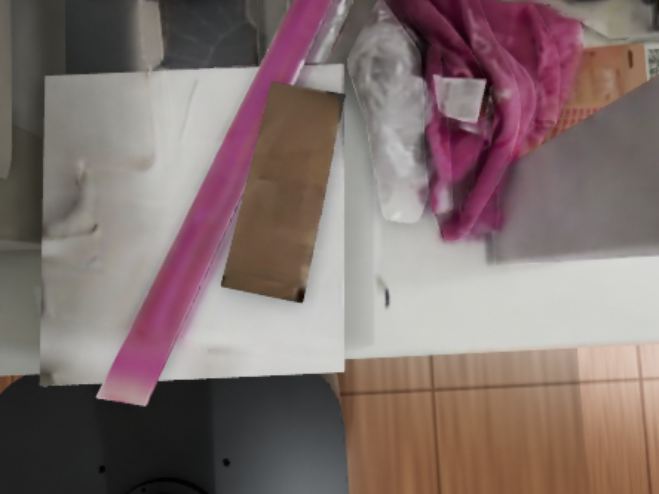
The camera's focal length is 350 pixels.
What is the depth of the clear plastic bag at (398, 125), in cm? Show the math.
True size ≈ 15.8 cm
Edges: (372, 10), (420, 216)
Size in the image = √((420 − 372)² + (216 − 10)²) = 212 px
Depth = focal length × true size ÷ size in the image = 350 × 15.8 ÷ 212 = 26.1 cm
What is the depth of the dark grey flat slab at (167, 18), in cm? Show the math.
True size ≈ 13.2 cm
Edges: (65, 20), (257, 17)
Size in the image = √((257 − 65)² + (20 − 17)²) = 192 px
Depth = focal length × true size ÷ size in the image = 350 × 13.2 ÷ 192 = 24.1 cm
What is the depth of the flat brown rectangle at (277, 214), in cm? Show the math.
True size ≈ 13.7 cm
Edges: (261, 295), (304, 87)
Size in the image = √((304 − 261)² + (295 − 87)²) = 212 px
Depth = focal length × true size ÷ size in the image = 350 × 13.7 ÷ 212 = 22.6 cm
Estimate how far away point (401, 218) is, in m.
0.27
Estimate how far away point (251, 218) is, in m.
0.22
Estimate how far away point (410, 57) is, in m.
0.26
